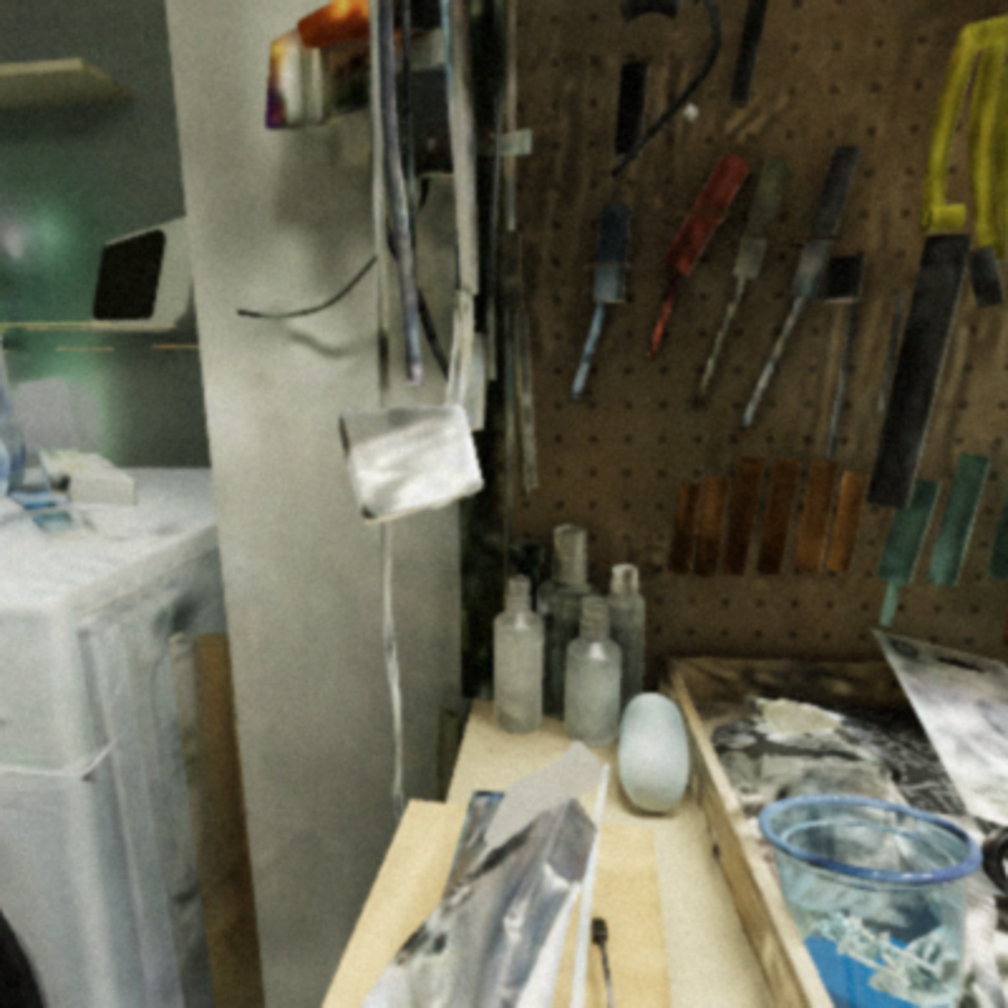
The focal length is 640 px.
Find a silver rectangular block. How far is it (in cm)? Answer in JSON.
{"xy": [414, 444], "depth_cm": 29.2}
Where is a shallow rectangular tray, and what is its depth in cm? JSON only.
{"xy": [784, 979], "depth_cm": 25.1}
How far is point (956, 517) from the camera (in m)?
0.44
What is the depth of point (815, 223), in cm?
40.7
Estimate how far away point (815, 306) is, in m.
0.44
